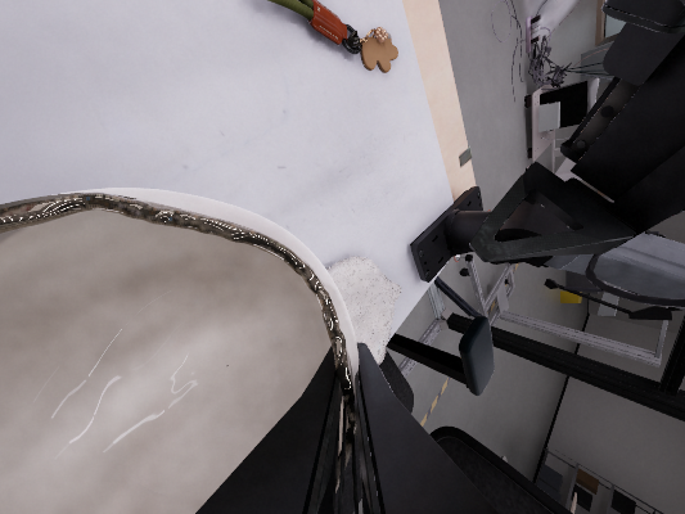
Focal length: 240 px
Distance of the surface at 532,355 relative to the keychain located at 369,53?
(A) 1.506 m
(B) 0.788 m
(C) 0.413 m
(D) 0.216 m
A
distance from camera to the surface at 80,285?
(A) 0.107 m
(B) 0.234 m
A
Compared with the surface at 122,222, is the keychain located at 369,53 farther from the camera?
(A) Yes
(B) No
A
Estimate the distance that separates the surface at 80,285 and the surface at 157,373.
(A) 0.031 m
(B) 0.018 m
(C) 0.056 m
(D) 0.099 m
C
